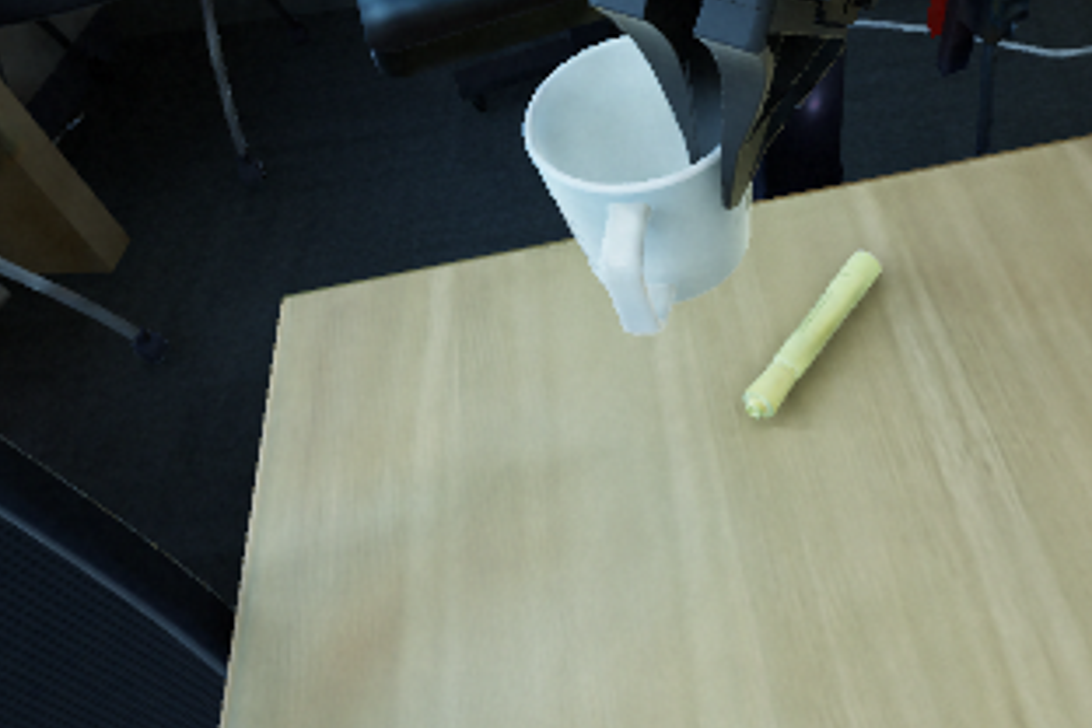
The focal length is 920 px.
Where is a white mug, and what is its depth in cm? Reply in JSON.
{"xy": [607, 180], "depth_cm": 44.3}
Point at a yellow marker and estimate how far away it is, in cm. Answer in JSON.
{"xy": [799, 351], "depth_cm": 48.4}
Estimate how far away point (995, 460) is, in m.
0.45
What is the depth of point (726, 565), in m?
0.43
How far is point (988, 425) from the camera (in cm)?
46.1
